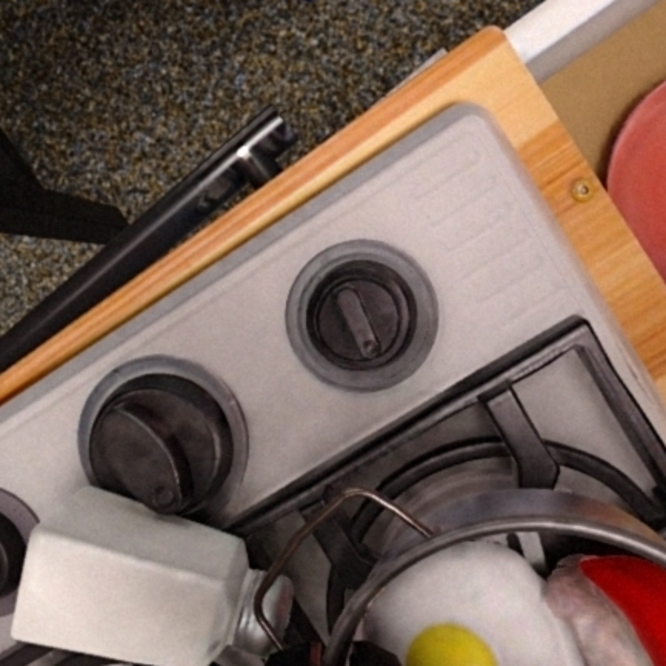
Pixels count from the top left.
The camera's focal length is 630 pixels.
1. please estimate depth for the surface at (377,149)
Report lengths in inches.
approximately 8.2 in
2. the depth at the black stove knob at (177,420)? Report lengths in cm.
approximately 20.1 cm
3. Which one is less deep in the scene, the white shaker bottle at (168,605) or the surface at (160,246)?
the white shaker bottle at (168,605)
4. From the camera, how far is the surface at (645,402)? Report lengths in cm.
approximately 19.4 cm
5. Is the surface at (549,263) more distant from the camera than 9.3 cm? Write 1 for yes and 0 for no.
1
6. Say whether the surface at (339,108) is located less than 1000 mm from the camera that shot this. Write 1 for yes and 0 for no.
1
